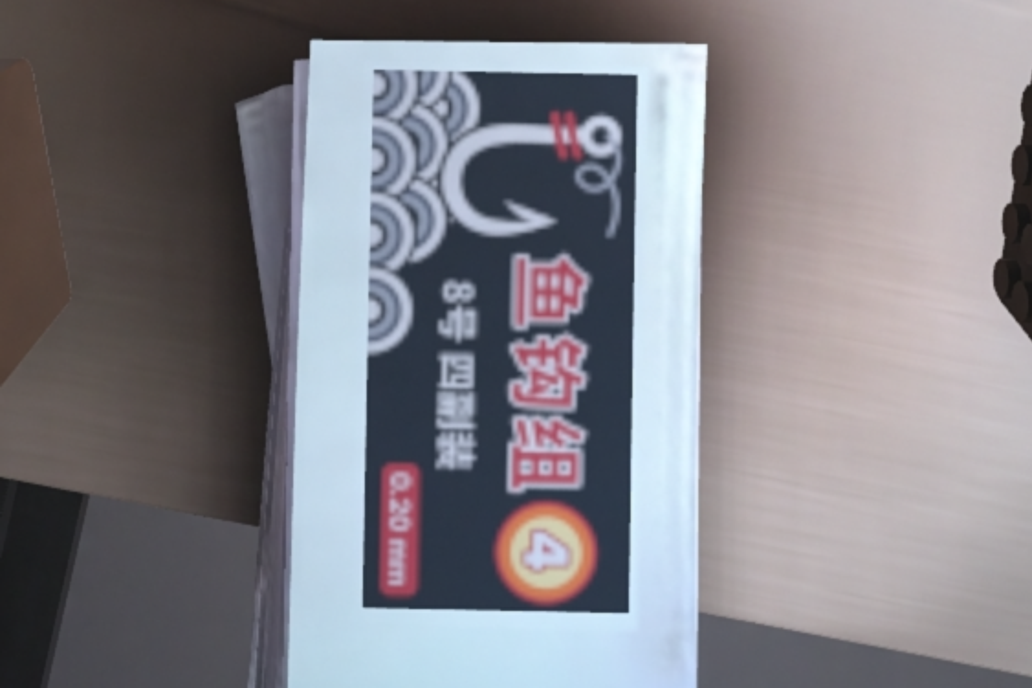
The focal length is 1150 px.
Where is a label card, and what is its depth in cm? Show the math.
Location: (494, 578)
Opposite edges: (295, 404), (696, 410)
Size in the image = √((696 - 295)² + (410 - 404)²) = 401 px
Actual size ≈ 4.5 cm
Depth = focal length × actual size / size in the image = 1150 × 4.5 / 401 = 12.9 cm
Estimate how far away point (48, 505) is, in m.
0.586
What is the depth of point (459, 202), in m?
0.130
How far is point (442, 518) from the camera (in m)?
0.129
